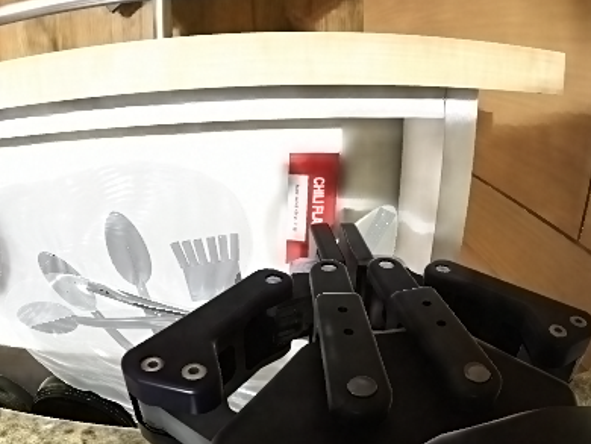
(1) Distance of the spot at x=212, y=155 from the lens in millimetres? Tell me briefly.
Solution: 220 mm from the camera.
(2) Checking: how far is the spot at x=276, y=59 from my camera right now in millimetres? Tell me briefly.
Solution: It's 127 mm away.
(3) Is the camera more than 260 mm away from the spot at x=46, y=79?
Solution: no
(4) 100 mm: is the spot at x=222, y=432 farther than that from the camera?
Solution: no
